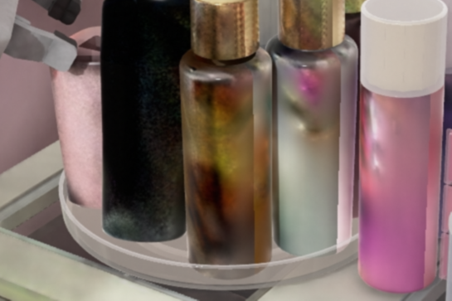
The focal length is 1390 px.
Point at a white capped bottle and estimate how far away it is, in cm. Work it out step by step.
Location: (397, 170)
Edges: (359, 186), (440, 189)
Span in pixels = √((440 - 359)² + (189 - 186)²) = 81 px
Physical span ≈ 4.8 cm
Distance from the camera = focal length · physical span / span in pixels = 1390 · 4.8 / 81 = 82.4 cm
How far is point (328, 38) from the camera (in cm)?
80.9
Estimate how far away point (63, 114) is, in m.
0.905
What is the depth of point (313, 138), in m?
0.829
